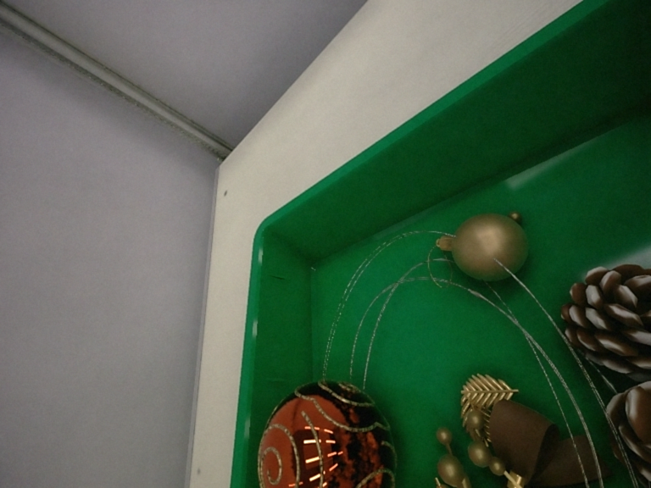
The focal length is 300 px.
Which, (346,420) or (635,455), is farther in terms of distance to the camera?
(346,420)

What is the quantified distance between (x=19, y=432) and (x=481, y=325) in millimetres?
342

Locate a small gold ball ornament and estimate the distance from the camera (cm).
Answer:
(503, 238), 13.2 cm

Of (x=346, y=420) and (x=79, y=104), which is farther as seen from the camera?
(x=79, y=104)

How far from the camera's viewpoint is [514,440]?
112 millimetres

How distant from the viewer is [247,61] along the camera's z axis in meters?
0.488

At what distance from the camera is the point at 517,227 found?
13.6 centimetres

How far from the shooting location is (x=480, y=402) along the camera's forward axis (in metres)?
0.128

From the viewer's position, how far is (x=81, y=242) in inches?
13.28

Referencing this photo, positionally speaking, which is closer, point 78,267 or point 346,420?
point 346,420

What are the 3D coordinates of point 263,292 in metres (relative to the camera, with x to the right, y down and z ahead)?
(-0.043, 0.034, 0.210)

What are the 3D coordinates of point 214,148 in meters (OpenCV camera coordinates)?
(-0.210, -0.181, 0.578)

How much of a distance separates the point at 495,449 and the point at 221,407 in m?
0.250

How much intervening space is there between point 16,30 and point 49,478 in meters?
0.518

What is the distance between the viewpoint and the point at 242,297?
13.25 inches

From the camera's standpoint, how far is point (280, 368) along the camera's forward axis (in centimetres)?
19.5

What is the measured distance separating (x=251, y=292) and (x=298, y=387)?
0.252 ft

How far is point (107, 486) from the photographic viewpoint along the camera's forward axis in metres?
0.256
